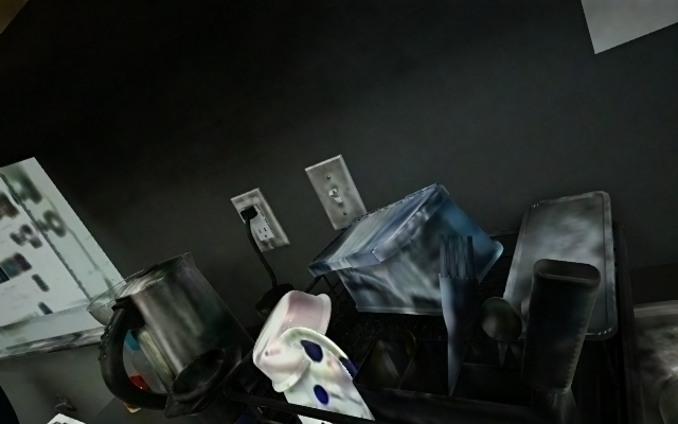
Input: Checking: how far is the blue fork at pixel (461, 295) from my camera right now? In inches, please. Number only.
Output: 11.4
Input: the depth at the spoon at pixel (505, 325)? In inches, please. Number only.
Output: 10.7
Input: Work out how far the bowl at pixel (303, 311) is from the camera's viewpoint. In inches, please. Number only.
Output: 16.9
Input: Which is at a greater distance from the camera, the black utensil at pixel (546, 353) or the silver electric kettle at pixel (171, 338)?
Output: silver electric kettle
Input: checking depth order, the spot at pixel (246, 316) or the spot at pixel (278, 30) nearer the camera?
Output: spot at pixel (278, 30)
Input: Compared with the spot at pixel (263, 187), is the spot at pixel (478, 222) farther from the camera?
Output: no
Input: How far does the camera sit from the spot at pixel (434, 119)? In inches, please. Number only.
Output: 19.1
Input: What's the z-distance of the spot at pixel (165, 197) from the camera? In inches, please. Number only.
Output: 28.6
